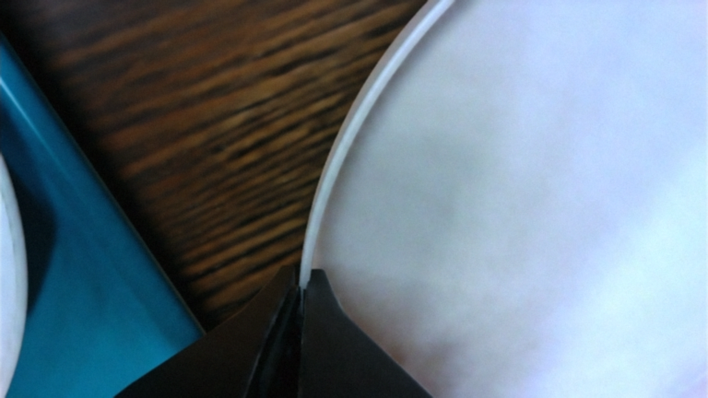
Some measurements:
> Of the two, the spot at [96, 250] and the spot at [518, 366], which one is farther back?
the spot at [518, 366]
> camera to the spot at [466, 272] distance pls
8 in
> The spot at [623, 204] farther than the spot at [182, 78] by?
2 in
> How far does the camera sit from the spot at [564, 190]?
8 in
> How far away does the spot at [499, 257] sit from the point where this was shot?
8 in
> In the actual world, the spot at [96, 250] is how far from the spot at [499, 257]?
4 in
